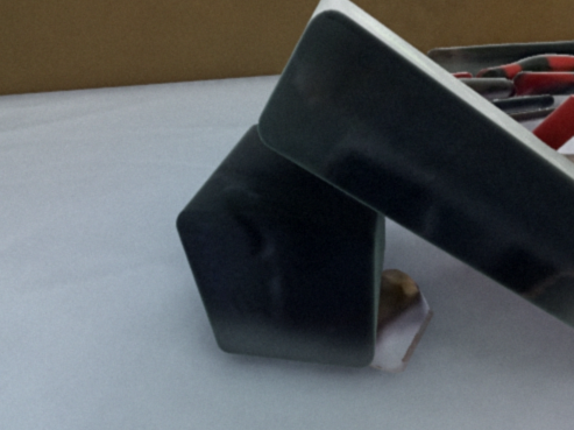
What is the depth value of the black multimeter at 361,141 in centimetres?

5.9 centimetres from the camera.

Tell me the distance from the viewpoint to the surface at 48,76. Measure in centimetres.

That's 30.5 centimetres.

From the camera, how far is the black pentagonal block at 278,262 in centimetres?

The depth is 7.5 centimetres.

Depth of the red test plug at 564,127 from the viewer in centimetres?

About 11.2 centimetres from the camera.

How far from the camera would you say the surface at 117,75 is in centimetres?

It's 31.8 centimetres away.

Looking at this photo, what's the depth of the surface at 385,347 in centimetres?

Roughly 9.6 centimetres from the viewpoint.

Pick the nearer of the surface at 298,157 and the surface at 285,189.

I'd say the surface at 298,157.

